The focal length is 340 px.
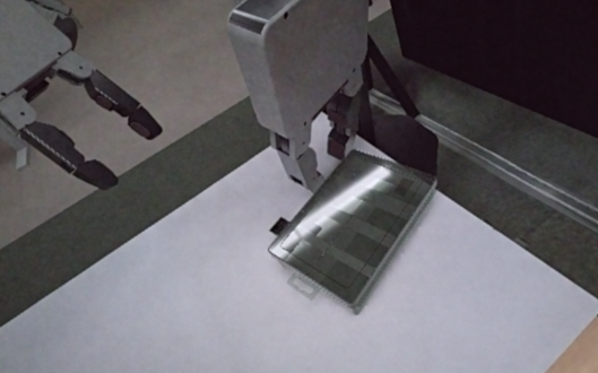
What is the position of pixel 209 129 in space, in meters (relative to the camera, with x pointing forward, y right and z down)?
(1.999, -0.522, -0.333)

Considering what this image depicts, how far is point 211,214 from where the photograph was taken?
557 mm

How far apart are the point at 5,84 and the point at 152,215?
1286 mm

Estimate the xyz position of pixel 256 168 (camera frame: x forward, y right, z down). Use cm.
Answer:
(59.7, -7.6, -3.1)

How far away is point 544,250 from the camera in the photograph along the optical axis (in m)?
1.011

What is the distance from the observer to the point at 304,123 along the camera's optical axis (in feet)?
1.168

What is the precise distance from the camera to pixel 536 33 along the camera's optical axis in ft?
3.625

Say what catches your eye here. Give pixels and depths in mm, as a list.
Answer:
- grey green compartment box [371,189]: 436 mm

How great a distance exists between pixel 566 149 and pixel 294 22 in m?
1.378

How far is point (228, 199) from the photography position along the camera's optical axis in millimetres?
567

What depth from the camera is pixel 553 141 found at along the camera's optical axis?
1.250 metres

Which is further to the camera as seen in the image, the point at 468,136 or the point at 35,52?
the point at 468,136

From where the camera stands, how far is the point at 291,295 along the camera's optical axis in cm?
42.4

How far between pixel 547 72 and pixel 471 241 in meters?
1.156

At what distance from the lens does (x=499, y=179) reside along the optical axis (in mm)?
1218

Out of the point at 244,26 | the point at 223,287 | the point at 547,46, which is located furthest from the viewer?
the point at 547,46

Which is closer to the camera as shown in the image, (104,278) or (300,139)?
(300,139)

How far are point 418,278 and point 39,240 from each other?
205.9cm
